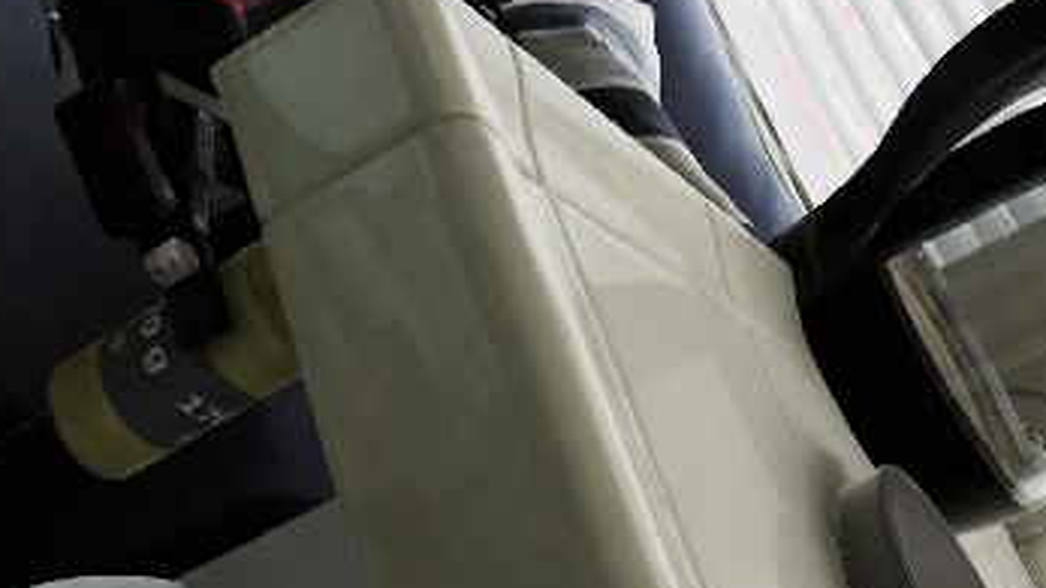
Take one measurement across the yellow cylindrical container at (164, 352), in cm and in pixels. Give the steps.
True size ≈ 5.2 cm
Endpoints: (141, 313), (208, 427)
Apparent size = √((208 − 141)² + (427 − 313)²) = 132 px
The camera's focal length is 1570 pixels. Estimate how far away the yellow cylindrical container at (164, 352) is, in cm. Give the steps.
Depth = focal length × true size / apparent size = 1570 × 5.2 / 132 = 61.8 cm
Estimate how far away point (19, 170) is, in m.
1.136
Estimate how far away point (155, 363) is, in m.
0.609
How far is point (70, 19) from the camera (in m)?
0.659
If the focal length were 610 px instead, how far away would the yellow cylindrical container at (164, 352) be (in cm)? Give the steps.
Depth = focal length × true size / apparent size = 610 × 5.2 / 132 = 24.0 cm
